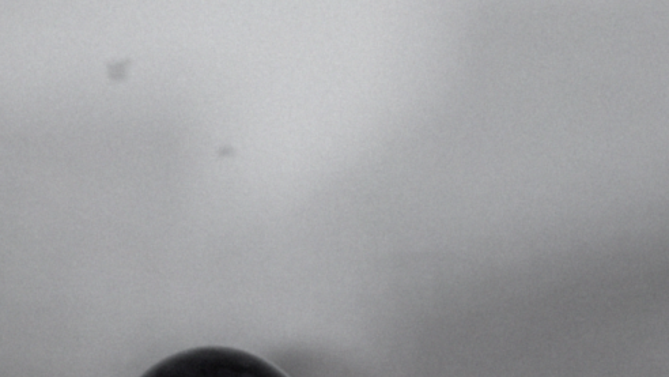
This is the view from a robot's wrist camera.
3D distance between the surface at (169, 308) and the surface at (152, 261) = 0.2 inches
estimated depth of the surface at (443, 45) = 3.9 inches
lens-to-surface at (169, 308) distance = 4.1 inches
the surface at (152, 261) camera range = 4.0 inches
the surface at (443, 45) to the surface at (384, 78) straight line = 0.3 inches
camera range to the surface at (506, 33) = 3.9 inches
